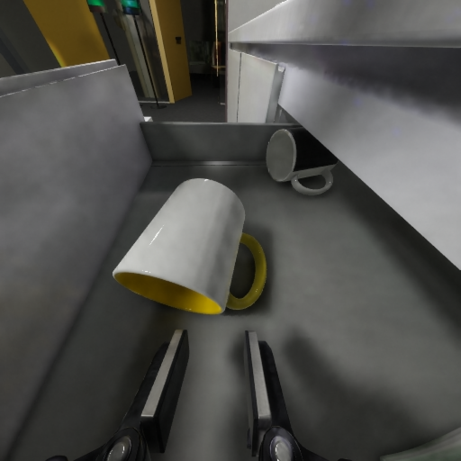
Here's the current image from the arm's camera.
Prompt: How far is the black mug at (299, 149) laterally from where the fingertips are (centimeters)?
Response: 10.9 right

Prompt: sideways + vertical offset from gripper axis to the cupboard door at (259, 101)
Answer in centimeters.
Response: 7.5 right / 28.8 up

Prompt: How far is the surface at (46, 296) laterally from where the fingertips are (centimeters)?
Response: 13.0 left

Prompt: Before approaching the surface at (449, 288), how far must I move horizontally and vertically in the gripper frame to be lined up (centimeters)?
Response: 24.7 right / 1.4 down

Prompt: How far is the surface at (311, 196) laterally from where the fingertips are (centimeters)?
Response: 14.6 right

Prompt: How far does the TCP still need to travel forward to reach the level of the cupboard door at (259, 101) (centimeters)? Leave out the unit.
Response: 33.1

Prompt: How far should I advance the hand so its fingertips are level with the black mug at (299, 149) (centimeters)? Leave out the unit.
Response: 17.0

